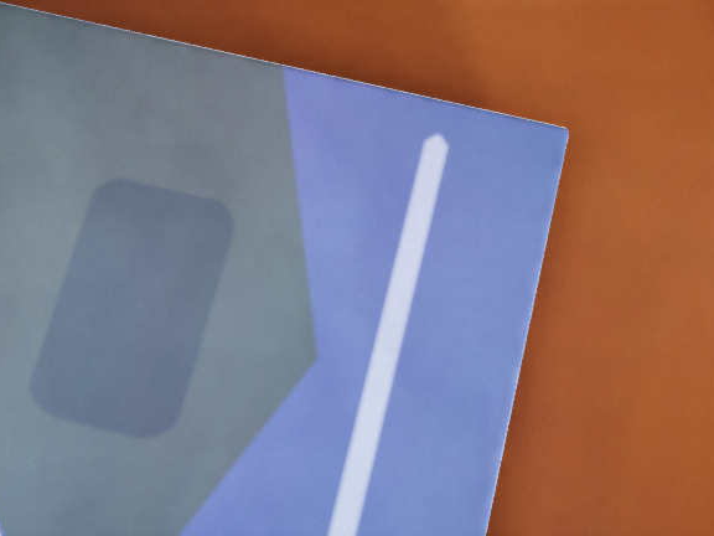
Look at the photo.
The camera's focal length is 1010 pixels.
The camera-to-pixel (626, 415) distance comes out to 17.1 centimeters.
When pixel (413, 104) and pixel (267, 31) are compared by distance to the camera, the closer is pixel (413, 104).
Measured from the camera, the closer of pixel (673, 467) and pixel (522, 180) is pixel (522, 180).
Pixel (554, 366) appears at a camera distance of 17.3 centimeters.
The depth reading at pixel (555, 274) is 17.7 centimeters.
